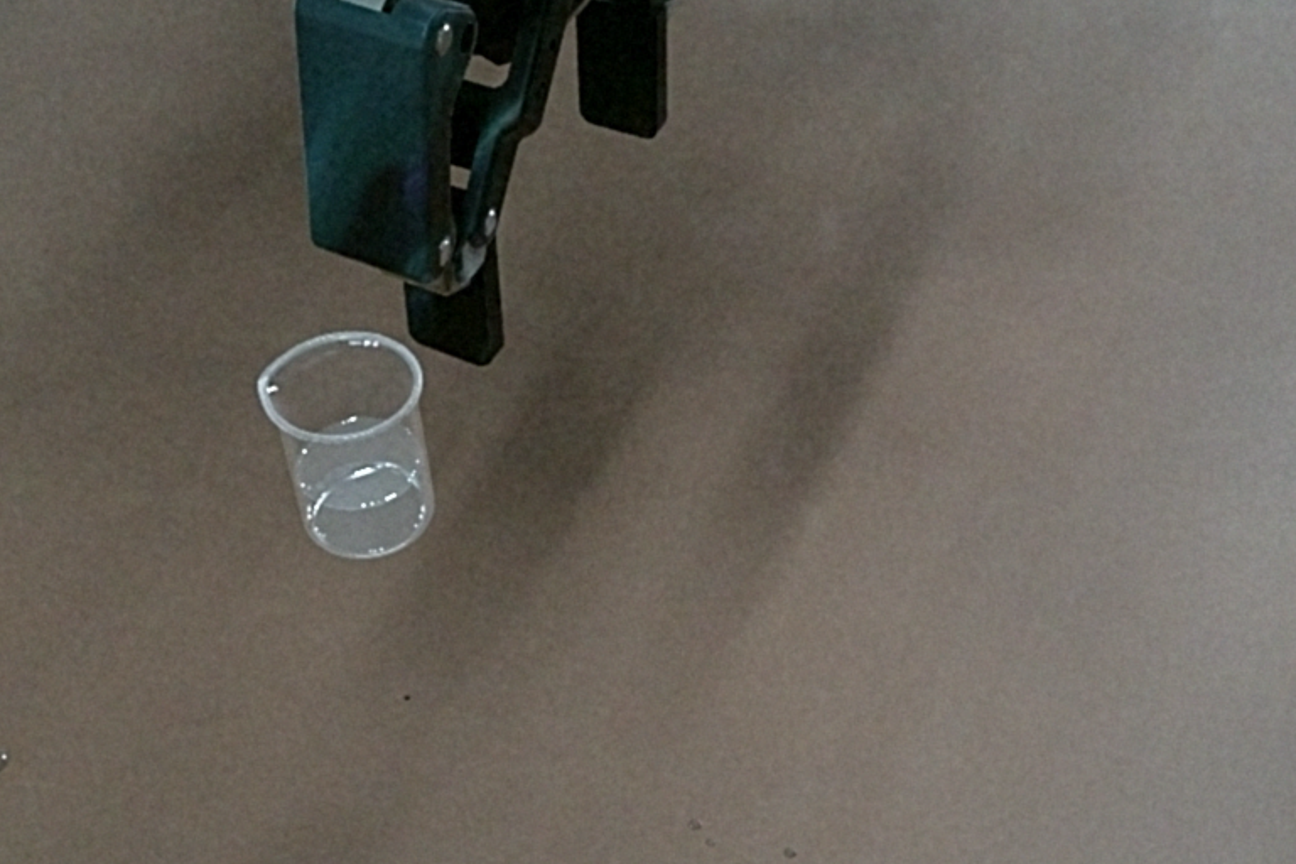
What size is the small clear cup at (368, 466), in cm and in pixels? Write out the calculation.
Actual span ≈ 7.3 cm
Endpoints: (324, 336), (398, 551)
Apparent span = √((398 - 324)² + (551 - 336)²) = 227 px
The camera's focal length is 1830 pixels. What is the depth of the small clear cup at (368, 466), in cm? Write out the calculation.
Depth = focal length × actual span / apparent span = 1830 × 7.3 / 227 = 58.9 cm
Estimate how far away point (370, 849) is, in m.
0.527
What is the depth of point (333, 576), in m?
0.595
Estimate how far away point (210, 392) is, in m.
0.652
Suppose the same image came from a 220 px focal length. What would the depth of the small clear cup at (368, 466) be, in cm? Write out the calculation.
Depth = focal length × actual span / apparent span = 220 × 7.3 / 227 = 7.1 cm
